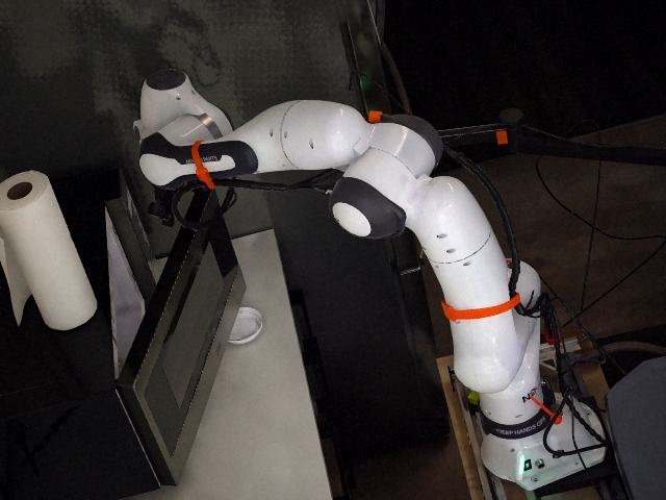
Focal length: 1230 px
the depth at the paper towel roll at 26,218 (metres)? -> ~1.97 m.
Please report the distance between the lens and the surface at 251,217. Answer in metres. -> ~2.69 m.
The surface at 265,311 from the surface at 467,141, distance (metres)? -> ~0.56 m.
